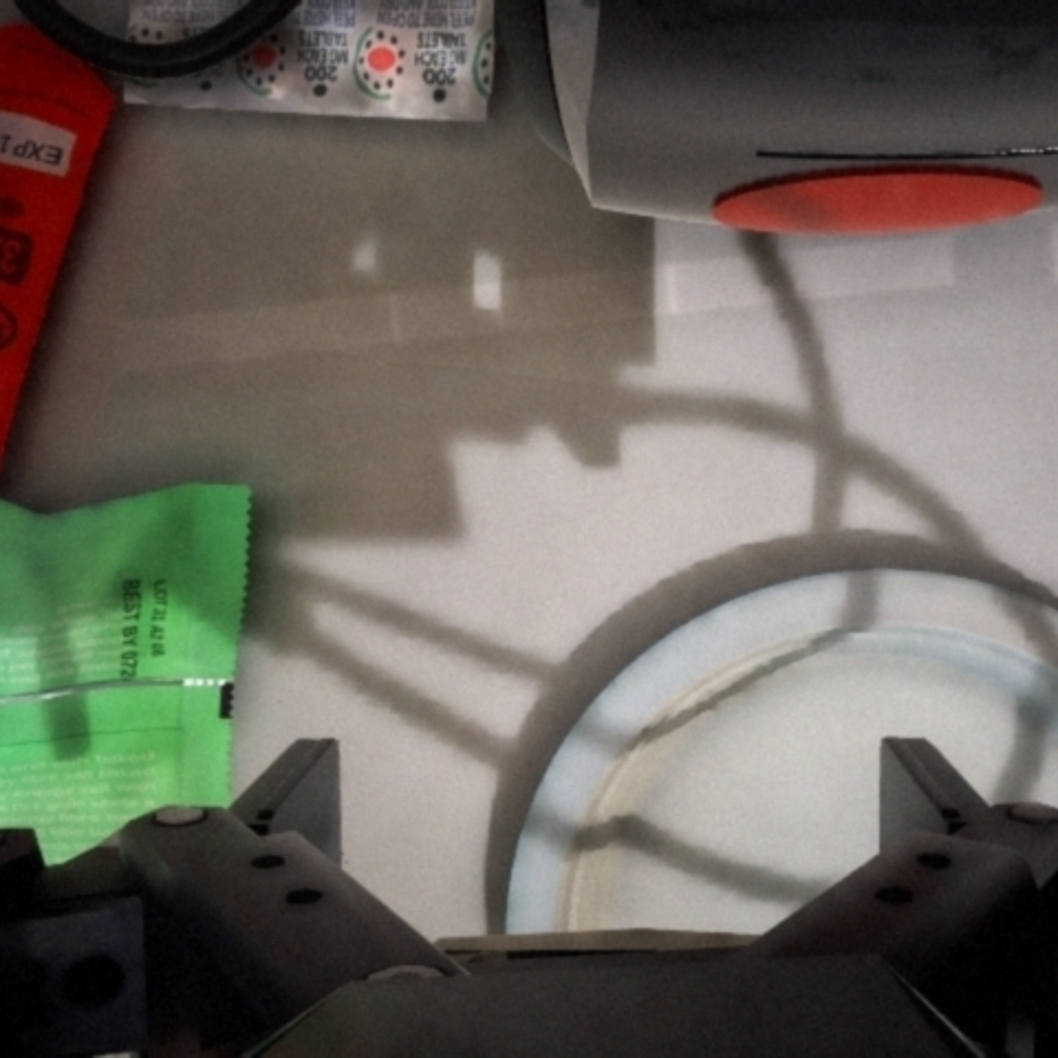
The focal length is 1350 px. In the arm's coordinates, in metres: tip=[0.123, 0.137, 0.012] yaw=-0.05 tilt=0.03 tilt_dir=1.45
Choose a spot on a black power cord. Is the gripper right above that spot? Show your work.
Black power cord: pixel (206, 51)
Where the gripper would land: (614, 687)
Error right in the image: about -0.078 m
Error up in the image: about 0.124 m
Image right, in the arm's axes = (cos(yaw), sin(yaw)) = (cos(-0.05), sin(-0.05)) = (0.999, -0.050)
Image up, in the arm's axes = (-sin(yaw), cos(yaw)) = (0.050, 0.999)
Move = error right * image right + error up * image up = -0.078 * (0.999, -0.050) + 0.124 * (0.050, 0.999) = (-0.072, 0.128) m
Goal = tip + move = (0.123, 0.137) + (-0.072, 0.128) = (0.051, 0.265) m
Length of the move = sqrt((-0.072)^2 + 0.128^2) = 0.147 m
Lined up (within 0.02 m)? 0.147 >= 0.02, so no
